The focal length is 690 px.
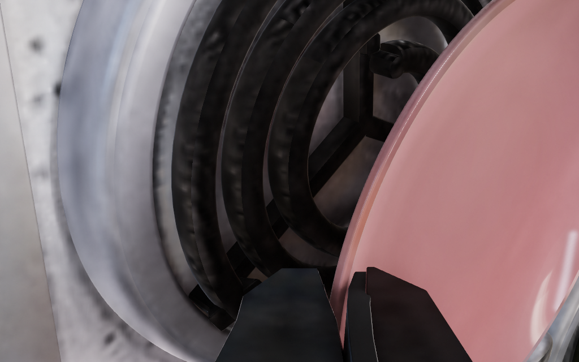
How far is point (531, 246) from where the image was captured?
0.160 m

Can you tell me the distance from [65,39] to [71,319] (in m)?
0.055

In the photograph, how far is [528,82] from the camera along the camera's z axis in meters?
0.131

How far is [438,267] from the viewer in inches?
5.24

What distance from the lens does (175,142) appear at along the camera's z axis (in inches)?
4.76

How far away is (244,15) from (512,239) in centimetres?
8.0

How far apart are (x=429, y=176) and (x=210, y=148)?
0.126 feet

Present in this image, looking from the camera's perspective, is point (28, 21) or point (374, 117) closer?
point (28, 21)

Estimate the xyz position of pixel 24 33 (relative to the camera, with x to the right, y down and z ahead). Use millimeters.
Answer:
(-42, -23, 109)

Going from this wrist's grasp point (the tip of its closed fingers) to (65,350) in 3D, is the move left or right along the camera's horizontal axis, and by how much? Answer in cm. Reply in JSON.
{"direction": "left", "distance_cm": 5.1}

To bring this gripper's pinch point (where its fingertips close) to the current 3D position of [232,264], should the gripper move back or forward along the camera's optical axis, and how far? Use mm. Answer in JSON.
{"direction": "forward", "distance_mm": 38}

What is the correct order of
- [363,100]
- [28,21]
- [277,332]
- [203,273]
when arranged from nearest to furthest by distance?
1. [277,332]
2. [28,21]
3. [203,273]
4. [363,100]

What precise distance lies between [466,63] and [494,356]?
0.262ft

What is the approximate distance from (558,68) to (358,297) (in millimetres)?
73

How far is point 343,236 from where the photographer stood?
0.506 feet

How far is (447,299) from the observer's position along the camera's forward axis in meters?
0.141

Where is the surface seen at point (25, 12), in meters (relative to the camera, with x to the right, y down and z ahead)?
(-0.042, -0.027, 0.108)

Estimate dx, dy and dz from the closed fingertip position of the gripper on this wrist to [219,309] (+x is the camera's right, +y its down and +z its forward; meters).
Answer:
(-0.021, 0.003, 0.032)

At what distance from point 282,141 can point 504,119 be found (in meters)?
0.042

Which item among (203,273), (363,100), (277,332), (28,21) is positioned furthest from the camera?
(363,100)

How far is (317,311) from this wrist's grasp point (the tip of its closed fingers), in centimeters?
1.8

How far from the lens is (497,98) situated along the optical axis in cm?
12.6

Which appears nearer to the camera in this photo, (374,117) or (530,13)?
(530,13)

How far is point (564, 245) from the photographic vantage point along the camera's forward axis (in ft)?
0.542

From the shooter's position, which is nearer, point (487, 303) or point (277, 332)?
point (277, 332)

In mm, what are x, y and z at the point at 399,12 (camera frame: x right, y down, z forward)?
(22, -34, 140)

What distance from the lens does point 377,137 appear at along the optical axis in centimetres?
16.1
